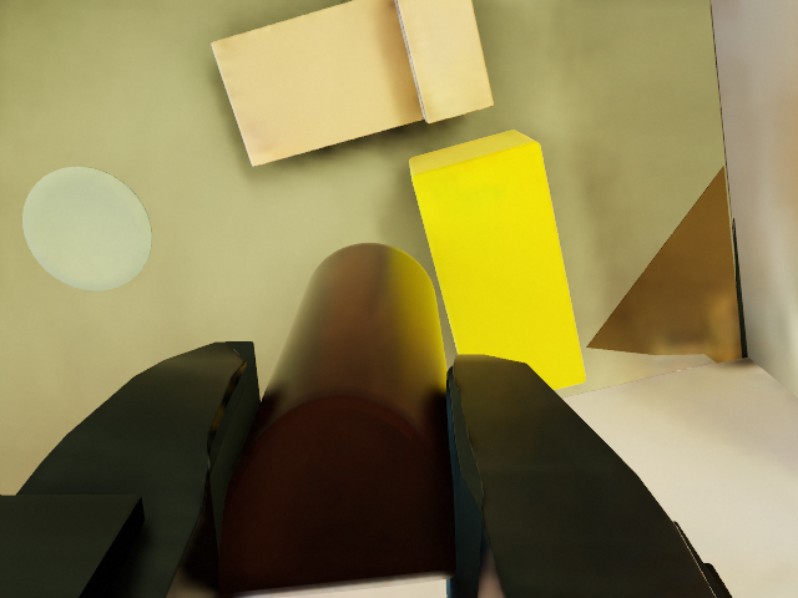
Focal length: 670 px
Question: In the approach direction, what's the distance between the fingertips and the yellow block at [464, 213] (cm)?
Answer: approx. 6.3 cm

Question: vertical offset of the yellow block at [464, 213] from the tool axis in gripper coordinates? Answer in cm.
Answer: 1.6 cm up

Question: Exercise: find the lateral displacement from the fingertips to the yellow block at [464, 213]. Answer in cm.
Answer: 2.0 cm to the right

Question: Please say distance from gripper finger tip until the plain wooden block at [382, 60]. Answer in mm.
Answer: approx. 91 mm

